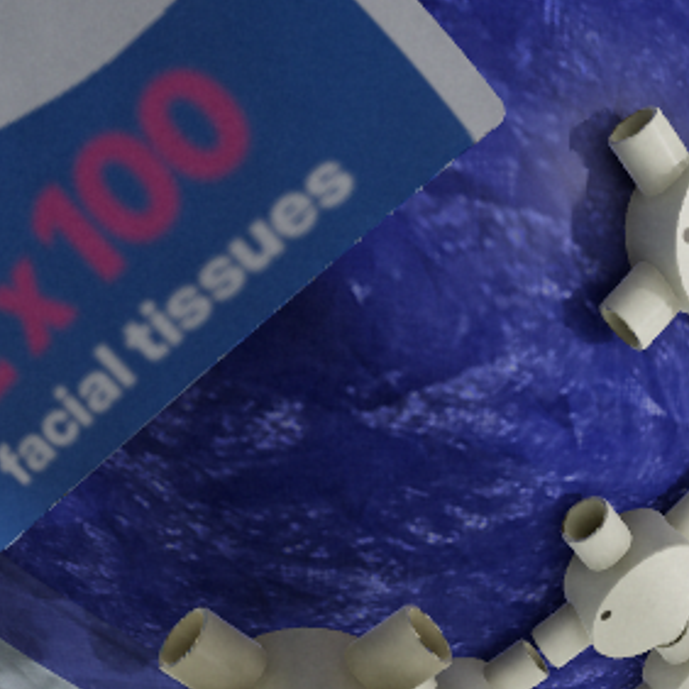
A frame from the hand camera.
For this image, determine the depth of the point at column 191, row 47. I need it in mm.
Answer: 82mm
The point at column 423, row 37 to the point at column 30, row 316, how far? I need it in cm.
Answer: 8.2cm
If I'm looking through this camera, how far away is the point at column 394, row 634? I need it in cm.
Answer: 16.1cm
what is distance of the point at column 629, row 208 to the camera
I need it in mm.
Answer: 209mm
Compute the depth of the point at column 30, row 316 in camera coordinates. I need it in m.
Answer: 0.090m
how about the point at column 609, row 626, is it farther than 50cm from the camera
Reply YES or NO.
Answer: NO
